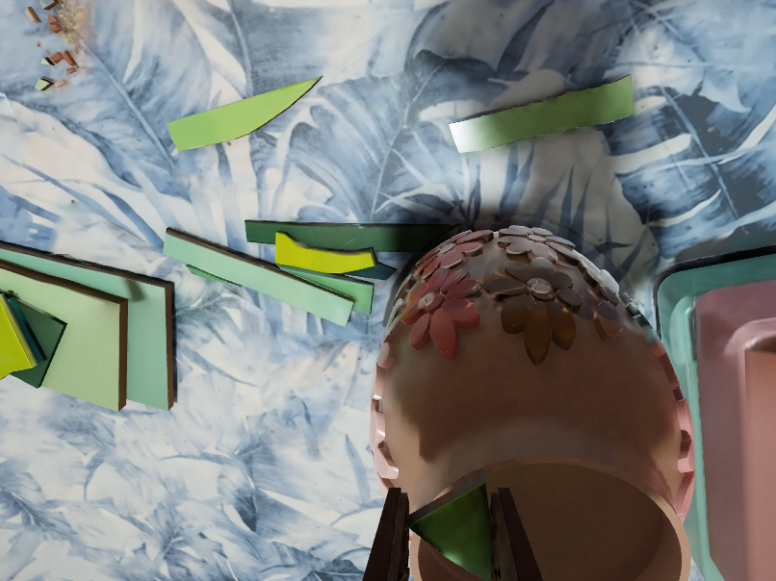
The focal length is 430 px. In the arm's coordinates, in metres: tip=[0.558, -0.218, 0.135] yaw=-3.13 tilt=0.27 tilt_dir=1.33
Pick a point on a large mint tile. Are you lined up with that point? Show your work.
Large mint tile: at (153, 316)
Going straight down, the gripper lands at: (454, 432)
Offset right in the picture: about -0.237 m
Offset up in the picture: about -0.037 m (as if seen from straight overhead; perspective puts the point's pixel above the landing spot)
Picture right, in the arm's axes = (cos(yaw), sin(yaw)) = (cos(-3.13), sin(-3.13)) = (-1.000, -0.012)
Picture up, in the arm's axes = (-sin(yaw), cos(yaw)) = (0.012, -1.000)
Move = offset right * picture right + offset up * picture up = -0.237 * (-1.000, -0.012) + (-0.037) * (0.012, -1.000) = (0.237, 0.040) m
Target = tip + move = (0.558, -0.218) + (0.237, 0.040) = (0.795, -0.178) m
Distance to move = sqrt(0.237^2 + 0.040^2) = 0.240 m
Lined up (within 0.02 m)? 0.240 >= 0.02, so no
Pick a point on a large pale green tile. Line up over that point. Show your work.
Large pale green tile: at (90, 366)
Going straight down, the gripper lands at: (454, 432)
Offset right in the picture: about -0.292 m
Offset up in the picture: about -0.079 m (as if seen from straight overhead; perspective puts the point's pixel above the landing spot)
Picture right, in the arm's axes = (cos(yaw), sin(yaw)) = (cos(-3.13), sin(-3.13)) = (-1.000, -0.012)
Picture up, in the arm's axes = (-sin(yaw), cos(yaw)) = (0.012, -1.000)
Move = offset right * picture right + offset up * picture up = -0.292 * (-1.000, -0.012) + (-0.079) * (0.012, -1.000) = (0.291, 0.083) m
Target = tip + move = (0.558, -0.218) + (0.291, 0.083) = (0.849, -0.135) m
Distance to move = sqrt(0.291^2 + 0.083^2) = 0.303 m
Lined up before moving (within 0.02 m)? 0.303 >= 0.02, so no
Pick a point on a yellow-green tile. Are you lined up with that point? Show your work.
Yellow-green tile: at (8, 353)
Going straight down, the gripper lands at: (454, 432)
Offset right in the picture: about -0.342 m
Offset up in the picture: about -0.061 m (as if seen from straight overhead; perspective puts the point's pixel above the landing spot)
Picture right, in the arm's axes = (cos(yaw), sin(yaw)) = (cos(-3.13), sin(-3.13)) = (-1.000, -0.012)
Picture up, in the arm's axes = (-sin(yaw), cos(yaw)) = (0.012, -1.000)
Move = offset right * picture right + offset up * picture up = -0.342 * (-1.000, -0.012) + (-0.061) * (0.012, -1.000) = (0.341, 0.065) m
Target = tip + move = (0.558, -0.218) + (0.341, 0.065) = (0.899, -0.153) m
Distance to move = sqrt(0.341^2 + 0.065^2) = 0.347 m
Lined up (within 0.02 m)? 0.347 >= 0.02, so no
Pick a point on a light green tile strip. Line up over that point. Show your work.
Light green tile strip: at (595, 99)
Going straight down, the gripper lands at: (454, 432)
Offset right in the picture: about 0.082 m
Offset up in the picture: about 0.123 m
Picture right, in the arm's axes = (cos(yaw), sin(yaw)) = (cos(-3.13), sin(-3.13)) = (-1.000, -0.012)
Picture up, in the arm's axes = (-sin(yaw), cos(yaw)) = (0.012, -1.000)
Move = offset right * picture right + offset up * picture up = 0.082 * (-1.000, -0.012) + 0.123 * (0.012, -1.000) = (-0.081, -0.124) m
Target = tip + move = (0.558, -0.218) + (-0.081, -0.124) = (0.477, -0.342) m
Distance to move = sqrt((-0.081)^2 + (-0.124)^2) = 0.148 m
Lined up before moving (within 0.02 m)? 0.148 >= 0.02, so no
